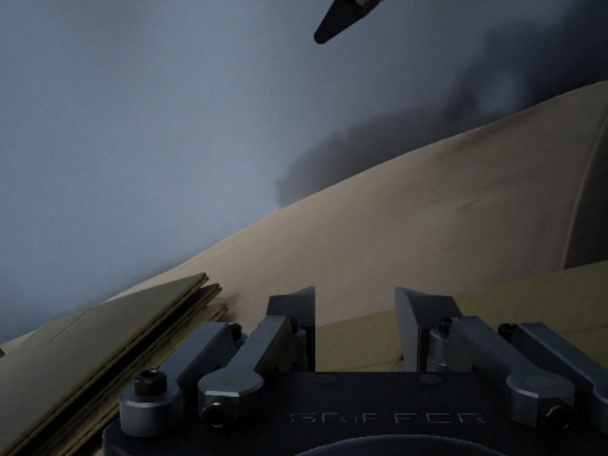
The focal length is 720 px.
**Question:** Which one's further back, the spot at pixel [21, 357] or the spot at pixel [407, 331]? Return JSON.
**Answer:** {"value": "spot at pixel [21, 357]"}

**Question:** Report the depth value at the spot at pixel [193, 341]. Measure in mm. Return JSON.
**Answer:** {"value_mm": 141}

**Question:** Identify the one closer to the camera: the spot at pixel [77, 353] or the spot at pixel [208, 440]. Return JSON.
**Answer:** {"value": "spot at pixel [208, 440]"}

